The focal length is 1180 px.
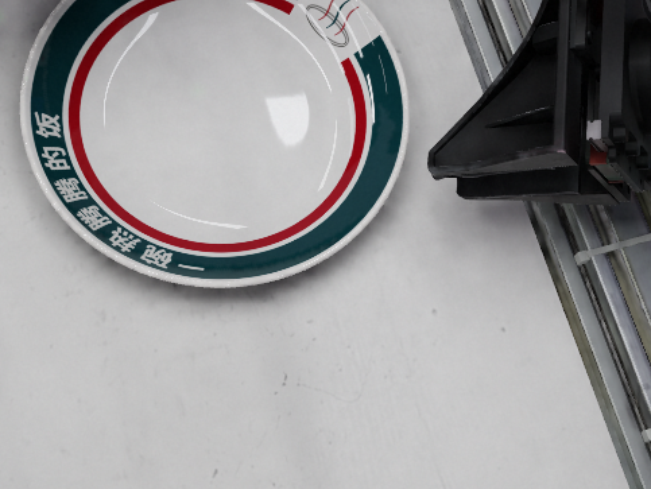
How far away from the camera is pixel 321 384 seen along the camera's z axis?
607mm

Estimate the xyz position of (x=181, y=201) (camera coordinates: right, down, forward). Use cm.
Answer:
(-7.6, -2.3, 62.3)

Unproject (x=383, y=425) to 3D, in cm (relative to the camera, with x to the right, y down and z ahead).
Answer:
(3.0, 9.1, 60.5)

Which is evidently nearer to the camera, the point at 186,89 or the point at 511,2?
the point at 186,89

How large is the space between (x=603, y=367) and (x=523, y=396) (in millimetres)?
58

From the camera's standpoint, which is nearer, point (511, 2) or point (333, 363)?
point (333, 363)

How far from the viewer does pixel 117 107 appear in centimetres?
63.6

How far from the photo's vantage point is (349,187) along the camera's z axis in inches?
24.76

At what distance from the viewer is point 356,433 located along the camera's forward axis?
1.974ft

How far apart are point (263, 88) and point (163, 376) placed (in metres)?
0.167

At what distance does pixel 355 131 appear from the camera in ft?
2.112

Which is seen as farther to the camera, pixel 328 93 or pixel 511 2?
pixel 511 2

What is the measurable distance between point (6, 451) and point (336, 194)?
0.209 meters

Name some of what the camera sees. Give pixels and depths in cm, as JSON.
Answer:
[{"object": "white round plate", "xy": [217, 61], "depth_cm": 65.2}]

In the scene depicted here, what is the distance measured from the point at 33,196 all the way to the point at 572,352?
296mm

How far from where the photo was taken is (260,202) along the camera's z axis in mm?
628

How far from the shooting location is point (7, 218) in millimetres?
615

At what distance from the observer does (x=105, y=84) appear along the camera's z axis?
0.638 meters
